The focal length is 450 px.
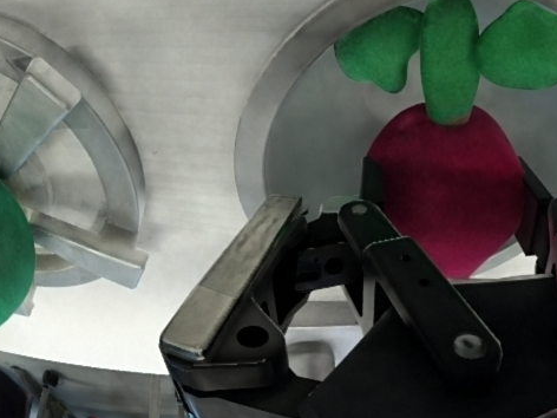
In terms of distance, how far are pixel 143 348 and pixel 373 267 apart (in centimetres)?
21.0

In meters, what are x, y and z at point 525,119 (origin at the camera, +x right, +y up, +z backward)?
(0.122, 0.042, -0.196)

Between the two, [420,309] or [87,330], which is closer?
[420,309]

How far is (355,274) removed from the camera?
0.126 m

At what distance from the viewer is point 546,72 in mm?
115

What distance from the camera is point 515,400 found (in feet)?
0.214

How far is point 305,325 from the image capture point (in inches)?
8.64

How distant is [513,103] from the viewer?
0.197m

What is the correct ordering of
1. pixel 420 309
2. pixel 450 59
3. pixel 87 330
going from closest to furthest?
pixel 420 309 < pixel 450 59 < pixel 87 330

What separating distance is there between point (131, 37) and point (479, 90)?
16.6 centimetres

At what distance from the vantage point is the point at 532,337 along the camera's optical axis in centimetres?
7.7

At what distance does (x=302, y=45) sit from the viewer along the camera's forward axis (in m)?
0.128

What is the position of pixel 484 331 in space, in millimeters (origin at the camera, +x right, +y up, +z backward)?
(35, -23, -73)

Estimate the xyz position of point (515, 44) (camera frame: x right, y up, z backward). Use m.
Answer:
(0.070, 0.048, -0.114)

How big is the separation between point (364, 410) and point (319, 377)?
0.154 m

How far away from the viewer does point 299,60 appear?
0.131 m

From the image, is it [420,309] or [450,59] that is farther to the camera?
[450,59]

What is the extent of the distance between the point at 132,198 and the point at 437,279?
113 millimetres

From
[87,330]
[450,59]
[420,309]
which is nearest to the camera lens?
[420,309]

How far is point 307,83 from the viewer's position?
183mm

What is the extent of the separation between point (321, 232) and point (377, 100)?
11.4 centimetres
